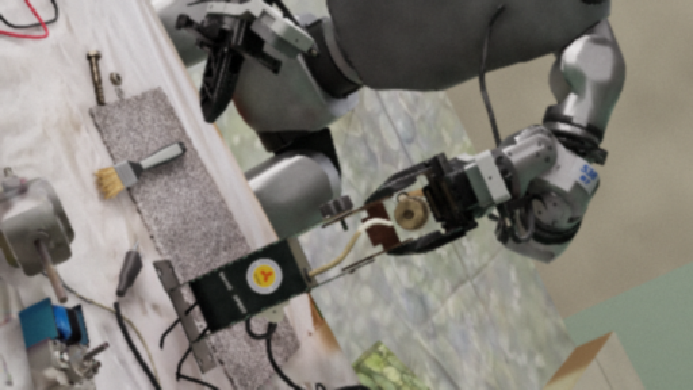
How distant is the small motor near 50,354 from the metal fan component near 41,243 in meters? Just the number. -> 0.09
What's the depth of the surface at 172,2 in this frame in meters? Just the number. -> 2.19
Range to the surface at 56,282 in meters? Just the number. -> 1.56
What's the camera's distance to the small motor near 50,354 in meters? Just the number. -> 1.60
Under 0.82 m from the camera, the black power cord near 127,280? -> No.
How far does the camera sit from the black rectangular box near 264,276 in meters? Just the number. -> 1.74
Which one is closer to the lens, the metal bolt near 95,54 or the metal fan component near 41,243, in this image? -> metal fan component
Camera distance of the surface at 487,12 in meters? Just the number. -> 2.03
